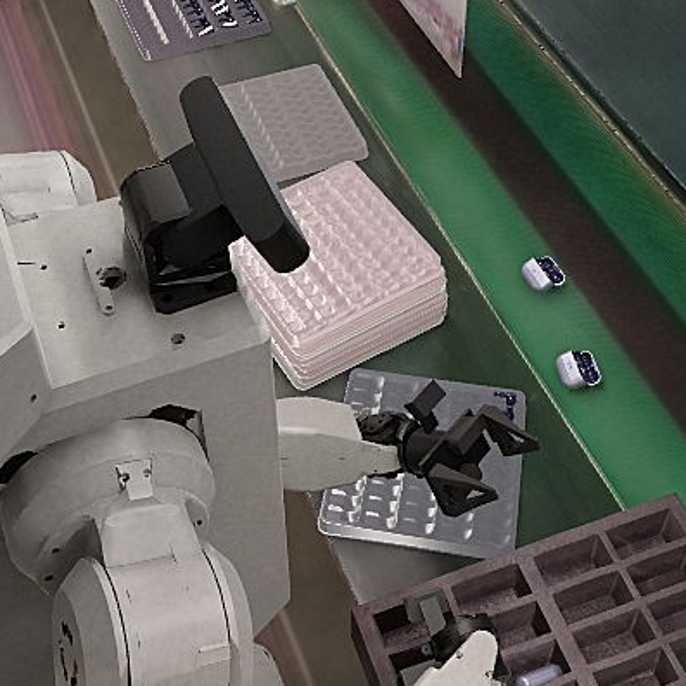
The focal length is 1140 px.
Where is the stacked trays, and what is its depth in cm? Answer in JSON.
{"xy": [315, 346], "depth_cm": 159.1}
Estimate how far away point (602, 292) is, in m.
1.789
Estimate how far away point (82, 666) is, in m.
0.721
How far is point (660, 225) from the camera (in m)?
1.893
